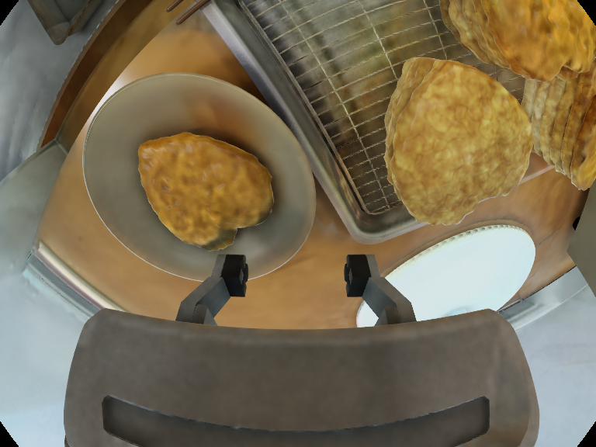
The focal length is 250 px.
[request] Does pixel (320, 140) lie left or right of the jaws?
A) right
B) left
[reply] A
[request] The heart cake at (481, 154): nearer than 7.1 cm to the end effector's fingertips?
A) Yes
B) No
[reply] B
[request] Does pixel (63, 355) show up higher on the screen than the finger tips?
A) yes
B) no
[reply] B
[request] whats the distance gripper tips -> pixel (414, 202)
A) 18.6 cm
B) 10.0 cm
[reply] B
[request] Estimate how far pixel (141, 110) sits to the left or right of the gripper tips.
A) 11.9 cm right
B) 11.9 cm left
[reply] B
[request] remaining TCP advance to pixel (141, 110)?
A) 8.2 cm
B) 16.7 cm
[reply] A
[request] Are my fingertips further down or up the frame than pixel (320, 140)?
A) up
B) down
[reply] B
